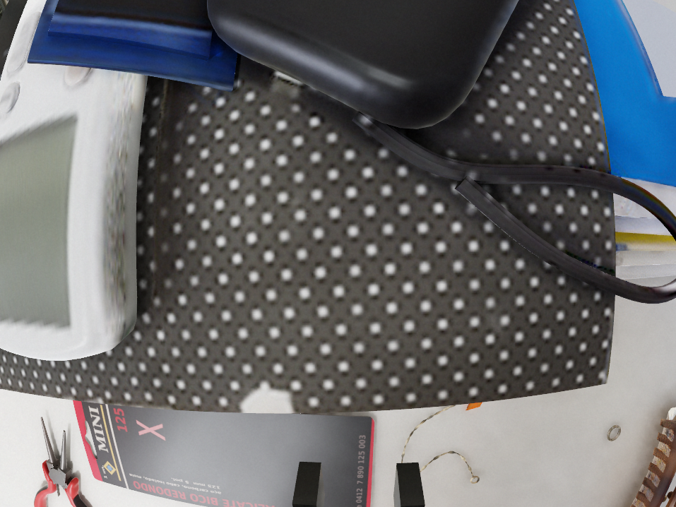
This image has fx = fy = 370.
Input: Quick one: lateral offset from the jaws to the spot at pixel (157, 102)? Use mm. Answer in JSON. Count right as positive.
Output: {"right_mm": -48}
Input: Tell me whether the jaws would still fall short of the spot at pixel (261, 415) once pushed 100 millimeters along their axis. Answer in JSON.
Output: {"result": false}
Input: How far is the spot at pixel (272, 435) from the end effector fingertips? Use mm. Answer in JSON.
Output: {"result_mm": 85}
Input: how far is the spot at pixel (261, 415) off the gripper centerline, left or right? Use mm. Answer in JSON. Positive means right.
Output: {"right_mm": -51}
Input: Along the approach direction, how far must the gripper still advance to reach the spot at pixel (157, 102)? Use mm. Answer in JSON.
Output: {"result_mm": 5}
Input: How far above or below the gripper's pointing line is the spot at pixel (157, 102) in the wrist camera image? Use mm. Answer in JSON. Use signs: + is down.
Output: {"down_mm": -113}
